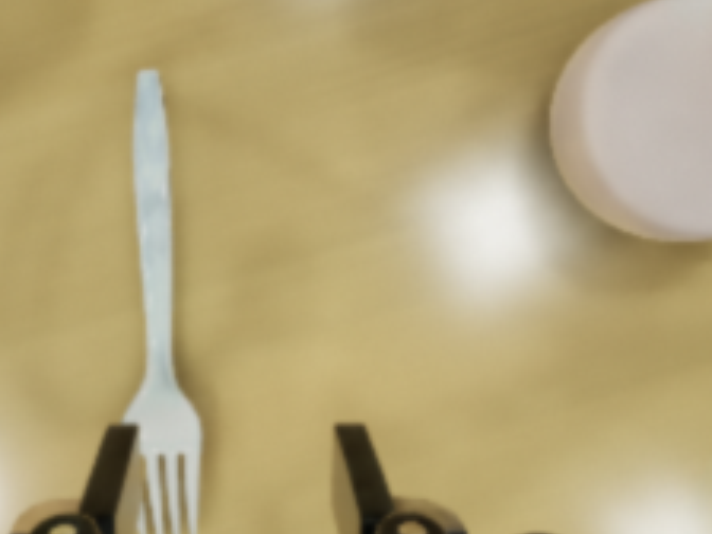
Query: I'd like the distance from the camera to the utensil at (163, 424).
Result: approx. 22.9 centimetres
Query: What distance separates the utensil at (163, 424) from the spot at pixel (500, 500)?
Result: approx. 11.8 centimetres
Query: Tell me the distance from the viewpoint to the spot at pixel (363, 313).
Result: approx. 25.6 centimetres
